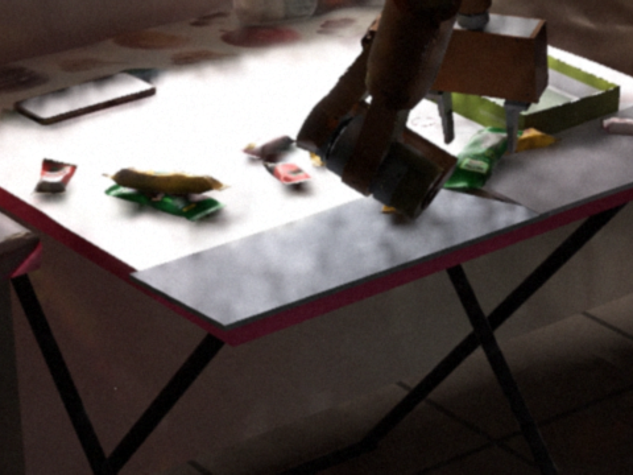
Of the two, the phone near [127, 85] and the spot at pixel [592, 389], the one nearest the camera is the phone near [127, 85].
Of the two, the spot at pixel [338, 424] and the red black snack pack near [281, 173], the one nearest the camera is the red black snack pack near [281, 173].
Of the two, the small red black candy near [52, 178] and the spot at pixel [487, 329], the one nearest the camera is the small red black candy near [52, 178].
